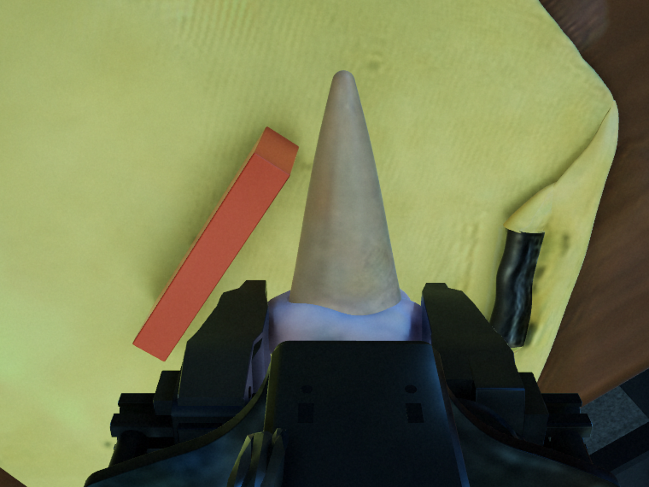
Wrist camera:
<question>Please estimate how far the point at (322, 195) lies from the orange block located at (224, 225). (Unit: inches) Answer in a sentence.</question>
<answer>The direct distance between the point at (322, 195) and the orange block located at (224, 225) works out to 2.9 in.</answer>
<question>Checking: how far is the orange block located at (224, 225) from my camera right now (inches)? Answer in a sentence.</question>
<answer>From the look of it, the orange block located at (224, 225) is 9.5 in from the camera.</answer>
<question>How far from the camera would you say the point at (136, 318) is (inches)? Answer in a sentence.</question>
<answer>The point at (136, 318) lies at roughly 11.6 in from the camera.</answer>
